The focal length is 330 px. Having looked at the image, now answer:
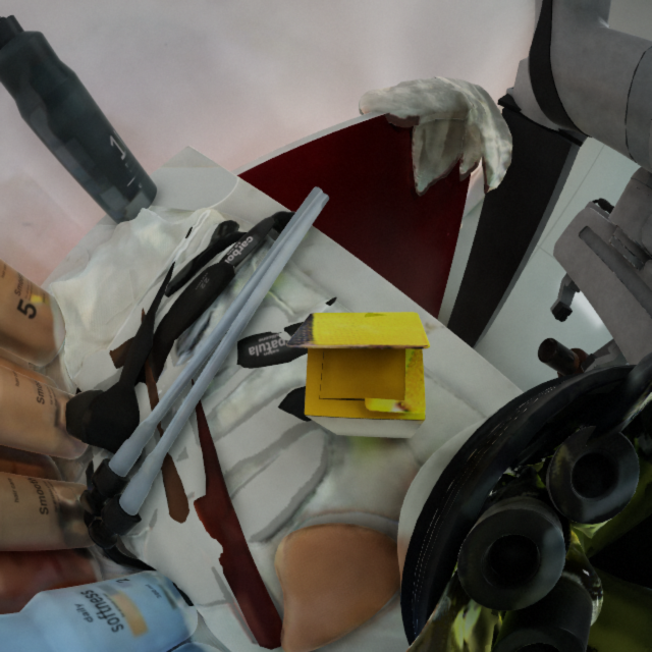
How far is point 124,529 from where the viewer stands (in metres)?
0.157

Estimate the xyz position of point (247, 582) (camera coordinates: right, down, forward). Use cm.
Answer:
(-4.5, 14.5, 14.5)

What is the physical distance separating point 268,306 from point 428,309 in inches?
37.40

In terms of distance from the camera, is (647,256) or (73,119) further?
(73,119)

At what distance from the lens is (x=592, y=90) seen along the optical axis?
125mm

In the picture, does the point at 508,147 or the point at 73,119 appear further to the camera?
the point at 508,147

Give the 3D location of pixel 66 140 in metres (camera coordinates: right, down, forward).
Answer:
(-0.240, -0.172, 0.205)

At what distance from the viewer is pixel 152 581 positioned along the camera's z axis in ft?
0.474

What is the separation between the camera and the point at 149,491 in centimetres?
17.9

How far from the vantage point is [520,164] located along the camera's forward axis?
0.510m

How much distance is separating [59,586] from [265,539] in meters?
0.166

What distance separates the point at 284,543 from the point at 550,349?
29.0 cm

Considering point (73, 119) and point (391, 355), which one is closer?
point (391, 355)

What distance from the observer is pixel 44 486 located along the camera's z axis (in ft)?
0.501

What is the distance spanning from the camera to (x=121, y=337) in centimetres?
23.6

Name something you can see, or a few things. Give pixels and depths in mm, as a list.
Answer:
- dark grey bottle [57,96]: 170 mm
- dark red comb [220,524]: 162 mm

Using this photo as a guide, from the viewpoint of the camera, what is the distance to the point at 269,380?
0.653 ft

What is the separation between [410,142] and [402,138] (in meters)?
0.019
